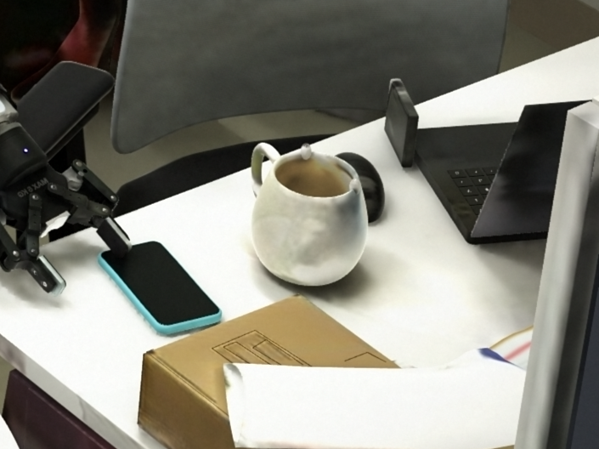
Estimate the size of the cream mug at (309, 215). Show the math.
Real size ≈ 13.9 cm
Edges: (309, 144), (309, 285)
Size in the image = 285 − 144 = 141 px
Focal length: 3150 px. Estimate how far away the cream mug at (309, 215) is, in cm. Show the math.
Depth = focal length × real size / size in the image = 3150 × 13.9 / 141 = 310.5 cm
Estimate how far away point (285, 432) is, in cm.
266.1
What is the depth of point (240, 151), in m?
3.719
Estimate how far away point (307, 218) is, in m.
2.993
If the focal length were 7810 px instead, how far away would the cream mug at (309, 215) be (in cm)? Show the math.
Depth = focal length × real size / size in the image = 7810 × 13.9 / 141 = 769.9 cm
